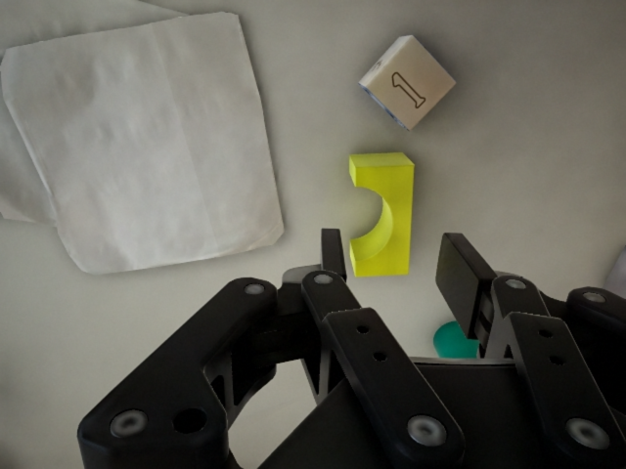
Prompt: What's the length of the vector from the white napkin seen at 132,185 to the yellow block seen at 395,234? Report lengths in inches.
Response: 5.6 in.

Prompt: What's the z-distance of the cube seen at 404,95 from the camera? Report lengths in inches.
Response: 8.0 in.

Prompt: From this vantage point, how far off is the white napkin seen at 132,185? Report lengths in inches.
Response: 9.5 in.

Prompt: Compute the depth of the yellow block seen at 395,234 in camera coordinates. Report lengths in inches.
Response: 9.0 in.

Prompt: Report the depth value at the spot at pixel 78,125. Report lengths in inches.
Response: 9.0 in.

